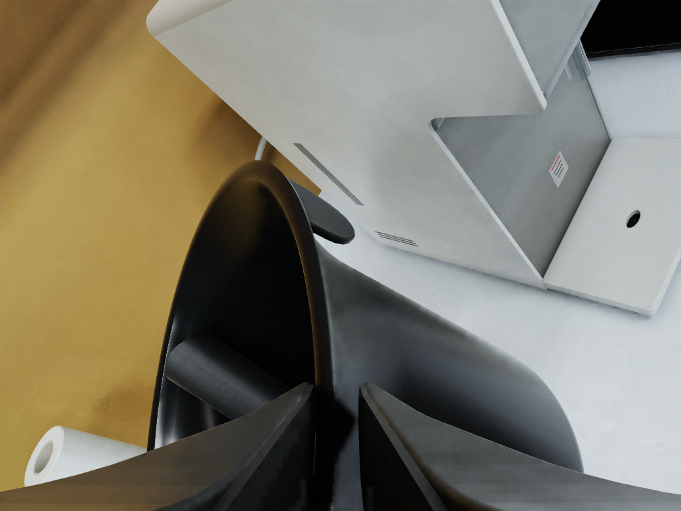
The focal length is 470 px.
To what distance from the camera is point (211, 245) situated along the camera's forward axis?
0.205m

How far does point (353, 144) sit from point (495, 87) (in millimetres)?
171

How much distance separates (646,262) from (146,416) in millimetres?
605

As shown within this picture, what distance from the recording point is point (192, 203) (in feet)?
1.972

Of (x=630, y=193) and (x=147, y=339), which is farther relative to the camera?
(x=147, y=339)

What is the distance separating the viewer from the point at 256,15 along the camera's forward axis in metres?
0.298

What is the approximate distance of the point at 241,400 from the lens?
208 millimetres

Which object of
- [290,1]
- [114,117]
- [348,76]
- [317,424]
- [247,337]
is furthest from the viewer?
[114,117]

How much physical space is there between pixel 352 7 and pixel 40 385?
53.5 centimetres

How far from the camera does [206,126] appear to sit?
0.591m

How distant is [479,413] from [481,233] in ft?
0.959

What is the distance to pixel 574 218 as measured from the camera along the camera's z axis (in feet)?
1.522

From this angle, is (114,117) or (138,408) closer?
(114,117)

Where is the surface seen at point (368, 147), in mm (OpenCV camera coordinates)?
(23, -89, 387)

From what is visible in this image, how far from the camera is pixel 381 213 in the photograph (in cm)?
52.6

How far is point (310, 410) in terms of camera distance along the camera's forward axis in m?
0.084

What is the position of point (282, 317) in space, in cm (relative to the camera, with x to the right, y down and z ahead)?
(-2.8, 3.0, 23.1)

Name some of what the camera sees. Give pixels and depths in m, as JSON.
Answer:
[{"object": "dark grey bar", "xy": [231, 397], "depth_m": 0.208}]
